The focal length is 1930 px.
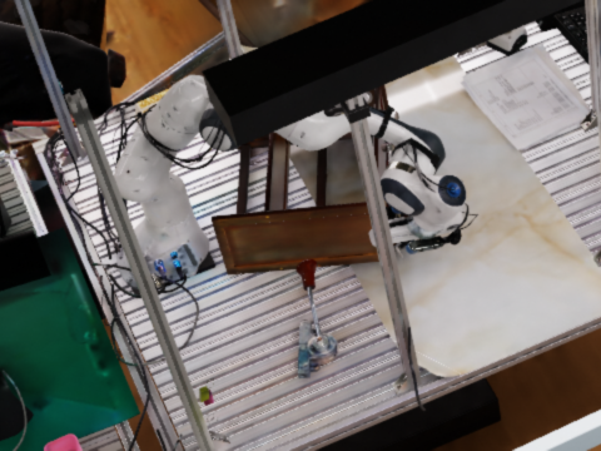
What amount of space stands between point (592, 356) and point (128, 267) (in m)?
1.342

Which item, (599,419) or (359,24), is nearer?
(359,24)

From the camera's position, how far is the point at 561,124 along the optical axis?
184.08 inches

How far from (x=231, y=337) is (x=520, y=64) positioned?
106.1 centimetres

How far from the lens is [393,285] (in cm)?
401.6

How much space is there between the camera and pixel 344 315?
440.5 centimetres

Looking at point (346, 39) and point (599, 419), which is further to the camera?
point (599, 419)

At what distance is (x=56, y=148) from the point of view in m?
4.917

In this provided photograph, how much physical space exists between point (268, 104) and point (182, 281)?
206.9cm

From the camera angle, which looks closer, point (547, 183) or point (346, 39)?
point (346, 39)

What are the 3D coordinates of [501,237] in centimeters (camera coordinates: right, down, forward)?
(46.8, 2.8, 448.2)

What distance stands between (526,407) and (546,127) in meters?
0.811

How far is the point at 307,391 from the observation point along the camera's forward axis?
14.036 feet

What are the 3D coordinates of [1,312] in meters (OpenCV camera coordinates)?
(-0.716, 0.209, 4.633)

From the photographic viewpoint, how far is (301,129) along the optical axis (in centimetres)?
401.5

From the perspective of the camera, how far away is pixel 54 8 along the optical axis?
569.9cm

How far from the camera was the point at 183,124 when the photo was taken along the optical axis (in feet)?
13.621
